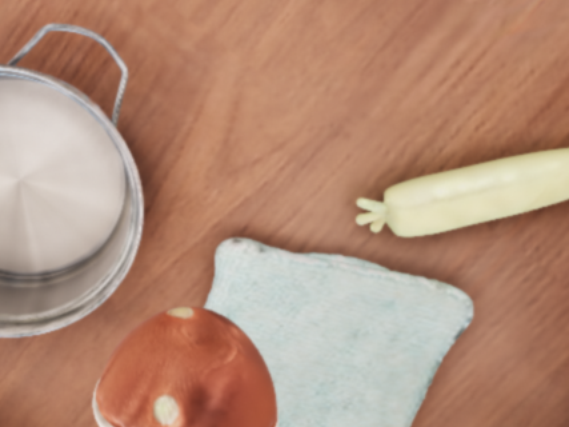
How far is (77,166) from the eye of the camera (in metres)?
0.235

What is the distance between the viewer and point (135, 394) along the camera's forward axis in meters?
0.161

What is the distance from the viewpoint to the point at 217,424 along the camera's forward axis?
16.1cm

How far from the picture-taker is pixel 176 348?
16.4cm

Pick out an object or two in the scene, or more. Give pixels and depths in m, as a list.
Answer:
- mushroom [173, 382]: 0.160 m

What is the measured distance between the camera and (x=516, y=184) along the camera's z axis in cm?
25.0
